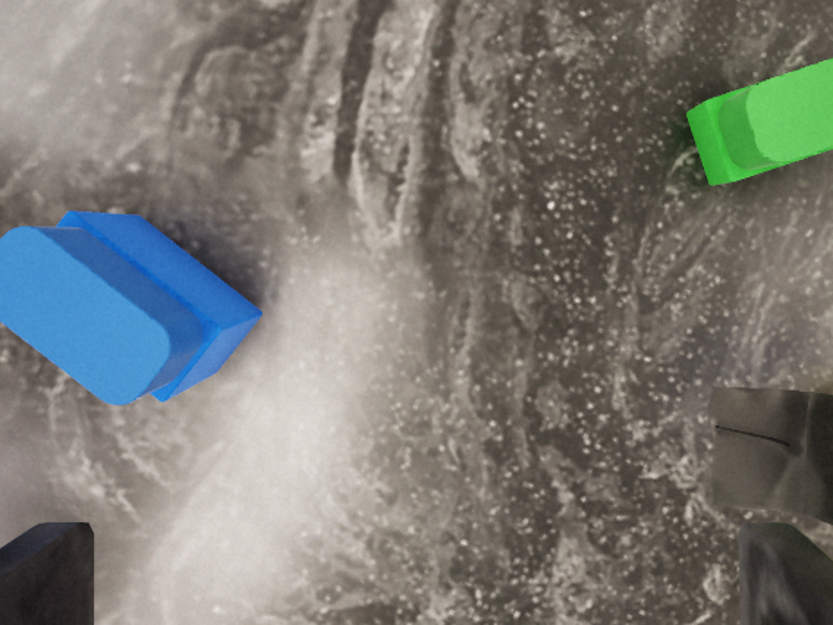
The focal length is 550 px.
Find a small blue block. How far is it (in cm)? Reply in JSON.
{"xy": [82, 289], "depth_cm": 16.0}
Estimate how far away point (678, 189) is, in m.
0.221
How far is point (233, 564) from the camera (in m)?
0.219
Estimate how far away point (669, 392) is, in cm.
22.1
